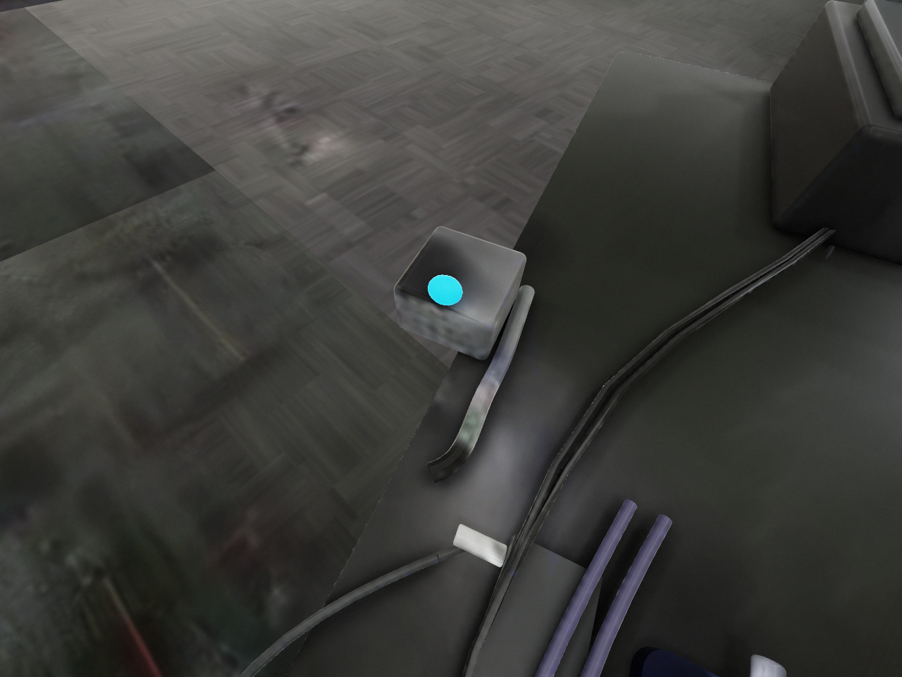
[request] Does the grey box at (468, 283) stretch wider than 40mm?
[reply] Yes.
